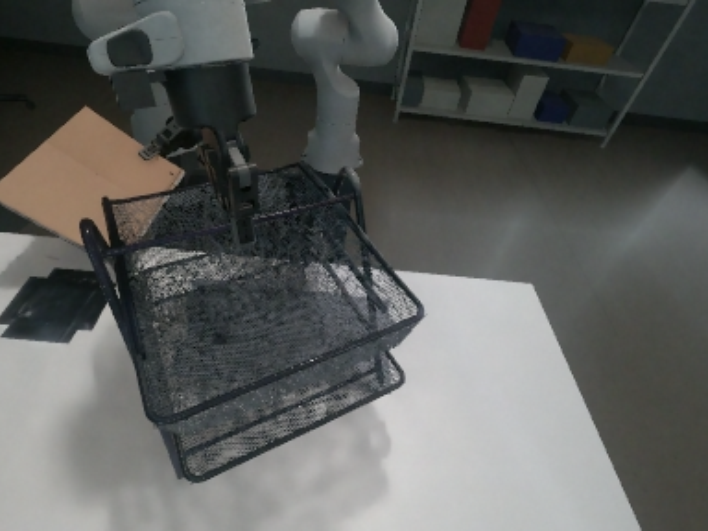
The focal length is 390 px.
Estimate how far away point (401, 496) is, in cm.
47.6
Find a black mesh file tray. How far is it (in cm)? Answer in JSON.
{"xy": [131, 305], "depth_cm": 36.2}
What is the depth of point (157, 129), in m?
1.071
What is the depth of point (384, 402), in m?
0.561
